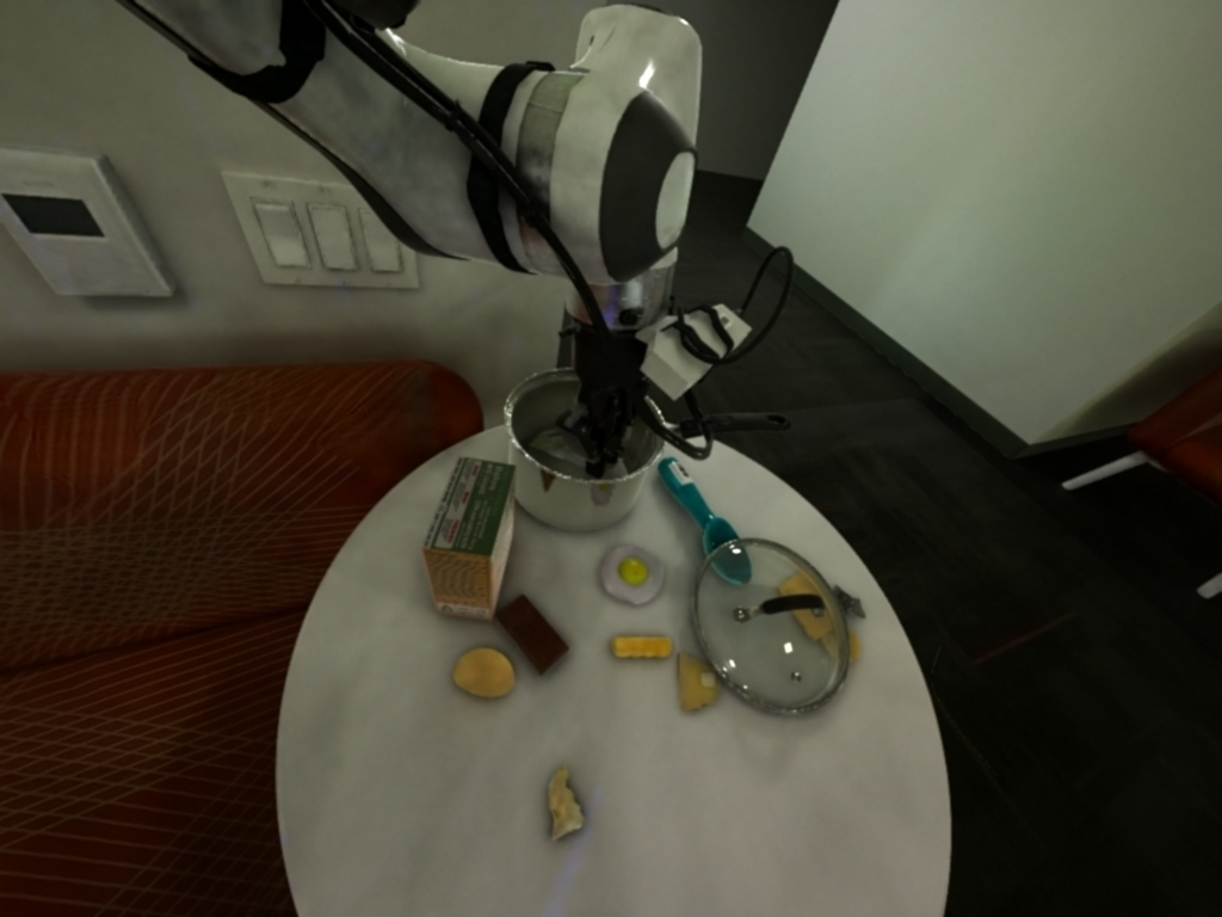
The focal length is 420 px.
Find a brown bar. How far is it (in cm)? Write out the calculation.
Location: (544, 647)
Edges: (508, 604), (556, 663)
Size in pixels = sqrt((556 - 508)^2 + (663 - 604)^2) = 76 px
Actual size ≈ 6.8 cm
Distance from the camera = focal length * actual size / size in pixels = 420 * 6.8 / 76 = 37.6 cm
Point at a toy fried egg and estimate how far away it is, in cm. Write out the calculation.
Location: (621, 576)
Edges: (602, 560), (659, 589)
Size in pixels = sqrt((659 - 602)^2 + (589 - 560)^2) = 64 px
Actual size ≈ 6.7 cm
Distance from the camera = focal length * actual size / size in pixels = 420 * 6.7 / 64 = 44.0 cm
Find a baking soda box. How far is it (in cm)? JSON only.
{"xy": [464, 535], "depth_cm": 31.0}
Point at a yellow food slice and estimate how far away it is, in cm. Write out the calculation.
Location: (495, 679)
Edges: (453, 672), (514, 672)
Size in pixels = 514 - 453 = 61 px
Actual size ≈ 5.0 cm
Distance from the camera = focal length * actual size / size in pixels = 420 * 5.0 / 61 = 34.4 cm
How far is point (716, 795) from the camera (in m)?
0.33
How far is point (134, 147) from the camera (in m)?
0.36
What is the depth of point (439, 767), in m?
0.31
